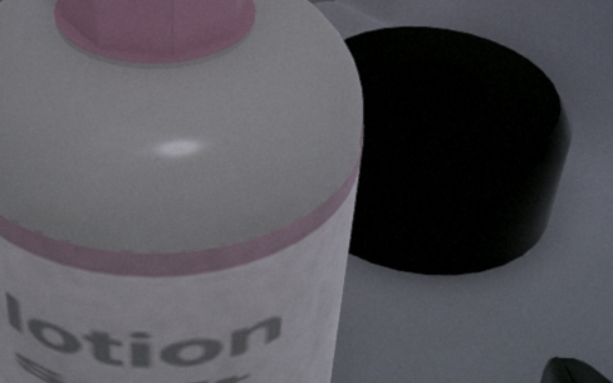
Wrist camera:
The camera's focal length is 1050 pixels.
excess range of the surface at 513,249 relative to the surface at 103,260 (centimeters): 10.1
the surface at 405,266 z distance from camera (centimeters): 19.3
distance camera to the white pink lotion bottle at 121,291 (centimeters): 9.7
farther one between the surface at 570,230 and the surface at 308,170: surface at 570,230
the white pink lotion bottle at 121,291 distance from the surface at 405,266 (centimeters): 10.2
